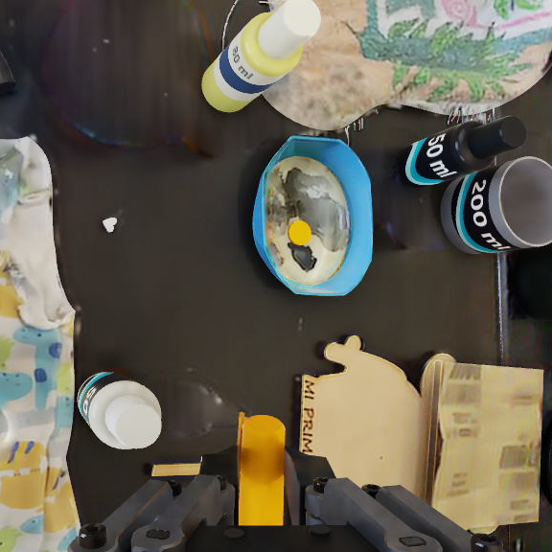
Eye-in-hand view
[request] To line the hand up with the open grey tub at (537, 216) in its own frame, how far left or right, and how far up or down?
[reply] right by 212 mm; up by 114 mm
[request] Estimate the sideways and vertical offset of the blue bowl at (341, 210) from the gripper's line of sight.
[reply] right by 65 mm; up by 116 mm
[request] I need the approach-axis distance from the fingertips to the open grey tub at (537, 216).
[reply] 193 mm
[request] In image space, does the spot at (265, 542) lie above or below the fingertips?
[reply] below
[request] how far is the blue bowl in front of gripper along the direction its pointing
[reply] 166 mm
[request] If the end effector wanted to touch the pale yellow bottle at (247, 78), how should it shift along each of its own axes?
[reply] left by 3 mm; up by 182 mm; forward by 88 mm
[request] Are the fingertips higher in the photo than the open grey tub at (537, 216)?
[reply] no
